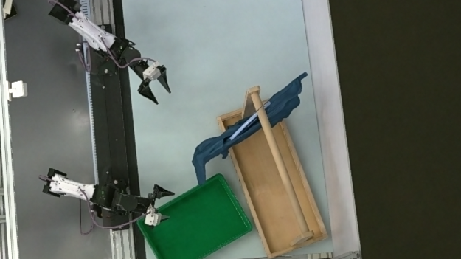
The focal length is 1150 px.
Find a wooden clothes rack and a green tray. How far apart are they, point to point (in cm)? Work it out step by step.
Wooden clothes rack: at (276, 197), depth ~ 438.8 cm
Green tray: at (195, 233), depth ~ 439.9 cm
Offset across the image ~ 33.8 cm
Depth offset = 439.9 - 438.8 = 1.1 cm
Total distance = sqrt(offset across the image**2 + depth offset**2) = sqrt(33.8**2 + 1.1**2) = 33.8 cm
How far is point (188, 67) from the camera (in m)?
4.508
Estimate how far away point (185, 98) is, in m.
4.490
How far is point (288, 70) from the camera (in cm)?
446.5
